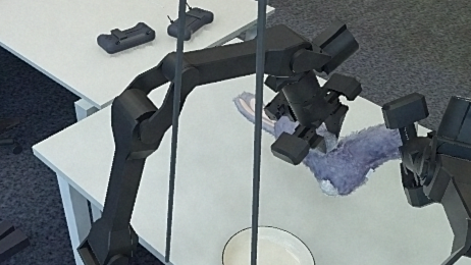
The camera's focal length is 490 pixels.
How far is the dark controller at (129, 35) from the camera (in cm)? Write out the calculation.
Physical span ≈ 17.7 cm
Edges: (99, 46), (152, 28)
Span in the image = √((152 − 99)² + (46 − 28)²) = 56 px
Depth = focal length × physical span ÷ span in the image = 490 × 17.7 ÷ 56 = 154.9 cm
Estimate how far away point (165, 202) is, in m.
1.097
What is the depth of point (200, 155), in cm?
120.6
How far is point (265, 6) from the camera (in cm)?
32.5
